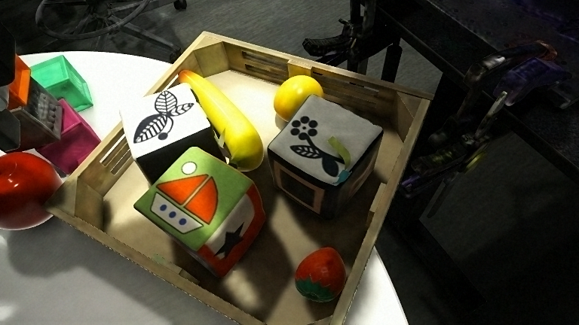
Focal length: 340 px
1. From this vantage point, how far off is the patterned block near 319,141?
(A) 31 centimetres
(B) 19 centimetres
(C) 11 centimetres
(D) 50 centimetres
A
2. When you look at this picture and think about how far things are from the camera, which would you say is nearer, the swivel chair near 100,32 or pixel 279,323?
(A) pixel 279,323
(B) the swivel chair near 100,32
A
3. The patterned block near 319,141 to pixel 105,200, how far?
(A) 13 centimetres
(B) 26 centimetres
B
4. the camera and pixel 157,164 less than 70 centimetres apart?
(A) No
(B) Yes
B
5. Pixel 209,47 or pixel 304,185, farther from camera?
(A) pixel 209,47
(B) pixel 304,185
A
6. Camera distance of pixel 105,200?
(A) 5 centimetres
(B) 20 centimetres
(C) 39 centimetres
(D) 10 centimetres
C
